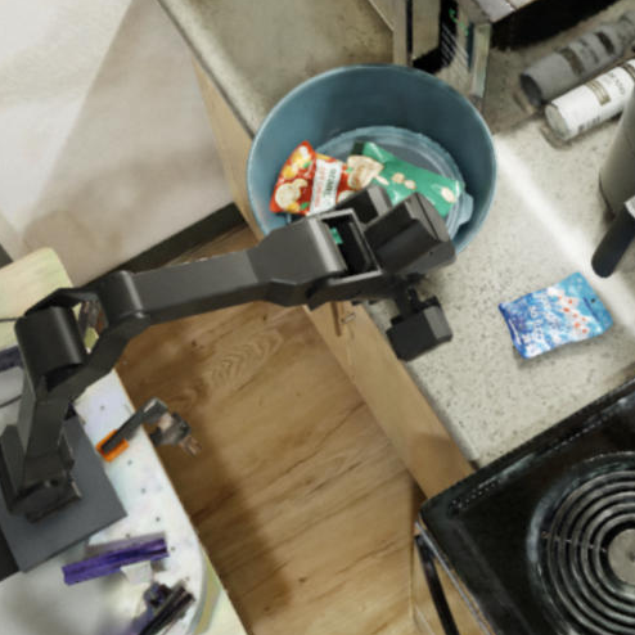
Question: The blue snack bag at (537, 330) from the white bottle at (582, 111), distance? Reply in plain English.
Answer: Looks like 1.0 ft.

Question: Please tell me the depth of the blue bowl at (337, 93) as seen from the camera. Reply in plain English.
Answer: Somewhere near 4.8 ft.

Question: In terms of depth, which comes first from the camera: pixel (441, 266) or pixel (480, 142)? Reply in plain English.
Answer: Looks like pixel (441, 266).

